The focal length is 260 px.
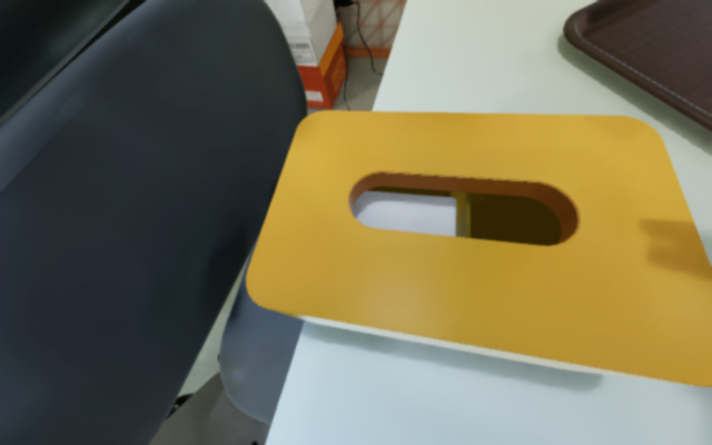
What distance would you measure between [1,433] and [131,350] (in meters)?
0.109

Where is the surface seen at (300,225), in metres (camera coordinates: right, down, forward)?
(-0.031, 0.002, 0.149)

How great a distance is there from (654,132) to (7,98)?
1.547 feet

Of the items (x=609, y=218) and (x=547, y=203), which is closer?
(x=609, y=218)

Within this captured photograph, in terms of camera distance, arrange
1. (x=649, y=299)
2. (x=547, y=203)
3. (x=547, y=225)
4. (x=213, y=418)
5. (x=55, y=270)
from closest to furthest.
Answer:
(x=649, y=299)
(x=547, y=203)
(x=547, y=225)
(x=55, y=270)
(x=213, y=418)

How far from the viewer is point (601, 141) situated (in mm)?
145

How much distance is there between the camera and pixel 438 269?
0.419 ft

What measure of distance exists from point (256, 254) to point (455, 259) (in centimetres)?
10.5

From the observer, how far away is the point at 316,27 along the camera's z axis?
106.8 cm

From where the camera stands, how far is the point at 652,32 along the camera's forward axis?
29.5 centimetres

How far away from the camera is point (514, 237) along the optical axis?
8.58 inches

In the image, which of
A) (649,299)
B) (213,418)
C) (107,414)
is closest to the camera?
(649,299)

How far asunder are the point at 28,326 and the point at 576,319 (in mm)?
439

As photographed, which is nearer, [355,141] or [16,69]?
[355,141]

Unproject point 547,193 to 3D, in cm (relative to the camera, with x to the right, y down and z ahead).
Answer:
(10.4, -1.6, 14.4)

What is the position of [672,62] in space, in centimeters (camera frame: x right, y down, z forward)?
(32.8, -16.6, 27.4)

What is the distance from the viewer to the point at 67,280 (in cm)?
27.4

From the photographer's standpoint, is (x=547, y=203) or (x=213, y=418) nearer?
(x=547, y=203)

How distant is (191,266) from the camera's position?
401mm

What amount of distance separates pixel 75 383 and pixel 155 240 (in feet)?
0.571

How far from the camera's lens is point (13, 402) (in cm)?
25.8

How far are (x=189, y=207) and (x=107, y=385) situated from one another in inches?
9.50

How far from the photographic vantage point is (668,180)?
131 mm
